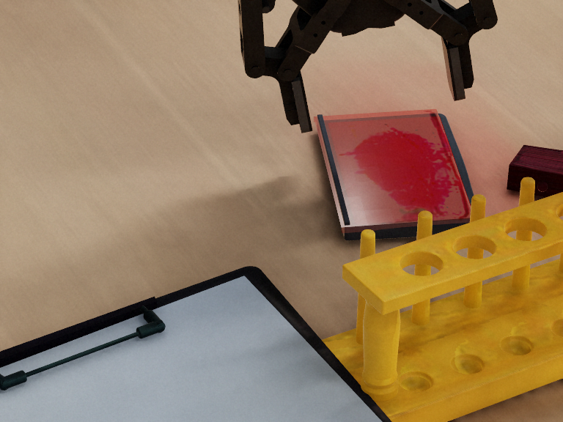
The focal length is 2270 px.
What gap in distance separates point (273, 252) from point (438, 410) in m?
0.180

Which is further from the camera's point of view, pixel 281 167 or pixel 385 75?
pixel 385 75

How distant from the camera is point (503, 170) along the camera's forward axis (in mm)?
1361

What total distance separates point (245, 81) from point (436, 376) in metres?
0.349

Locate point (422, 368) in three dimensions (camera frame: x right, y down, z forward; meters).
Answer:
(0.073, 0.081, 1.166)

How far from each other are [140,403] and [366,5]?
0.284 m

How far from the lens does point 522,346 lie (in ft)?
3.903

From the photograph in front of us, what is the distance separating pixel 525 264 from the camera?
3.704 feet

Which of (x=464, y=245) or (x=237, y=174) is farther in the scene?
(x=237, y=174)

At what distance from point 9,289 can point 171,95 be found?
0.752 ft

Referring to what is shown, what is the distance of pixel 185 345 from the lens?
3.882 ft

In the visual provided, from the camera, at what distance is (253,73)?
1301 mm

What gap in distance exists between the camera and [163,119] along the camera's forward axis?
1.409 m

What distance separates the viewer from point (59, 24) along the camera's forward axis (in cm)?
151.3

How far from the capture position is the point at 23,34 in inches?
59.11

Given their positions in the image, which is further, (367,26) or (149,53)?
(149,53)

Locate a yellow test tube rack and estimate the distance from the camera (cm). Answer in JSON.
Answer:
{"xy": [490, 362], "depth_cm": 117.1}

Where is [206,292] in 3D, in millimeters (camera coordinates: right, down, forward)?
(-40, 44, 1220)
